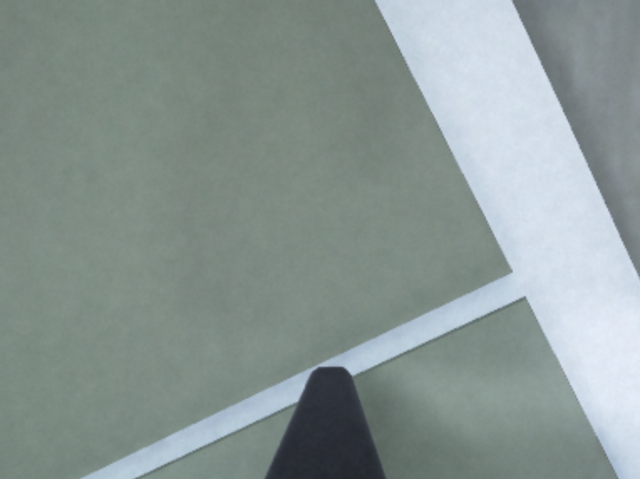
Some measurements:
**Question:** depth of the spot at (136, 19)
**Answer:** around 0.120 m

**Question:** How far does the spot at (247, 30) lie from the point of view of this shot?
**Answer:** around 0.117 m

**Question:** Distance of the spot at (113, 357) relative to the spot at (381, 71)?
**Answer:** around 0.065 m

